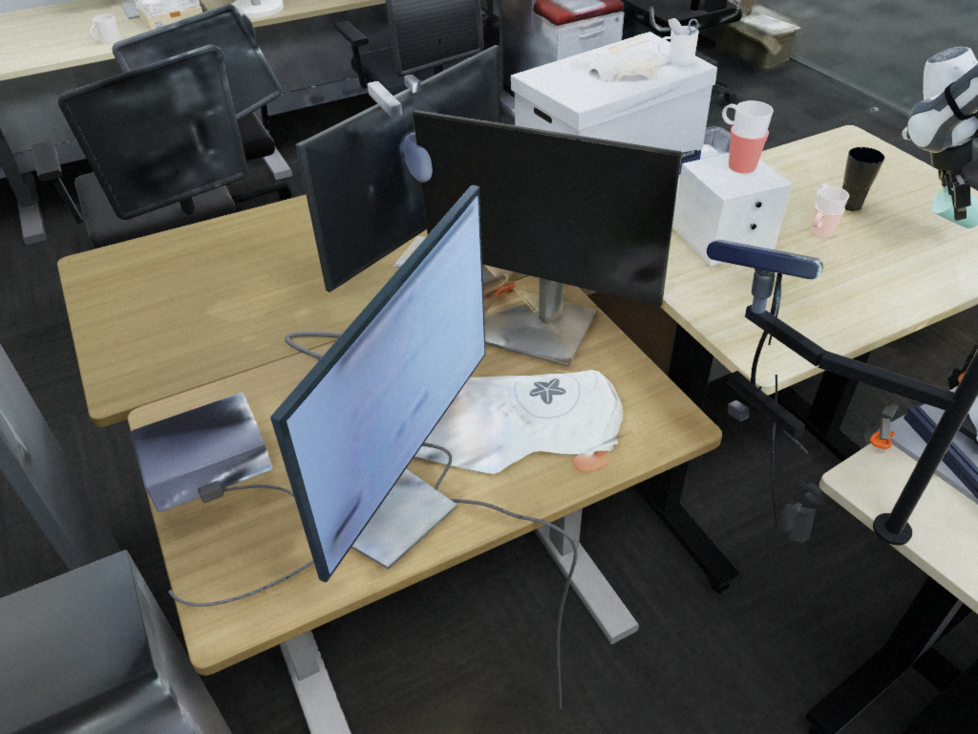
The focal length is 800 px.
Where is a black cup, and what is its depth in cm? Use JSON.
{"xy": [858, 165], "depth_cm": 178.2}
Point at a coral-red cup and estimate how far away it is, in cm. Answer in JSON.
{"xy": [738, 158], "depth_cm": 165.9}
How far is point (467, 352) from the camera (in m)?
1.439
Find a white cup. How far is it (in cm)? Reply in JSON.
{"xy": [748, 117], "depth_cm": 159.2}
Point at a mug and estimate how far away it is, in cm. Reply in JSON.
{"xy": [676, 56], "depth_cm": 218.9}
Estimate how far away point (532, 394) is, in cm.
162.2
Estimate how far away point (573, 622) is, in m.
2.092
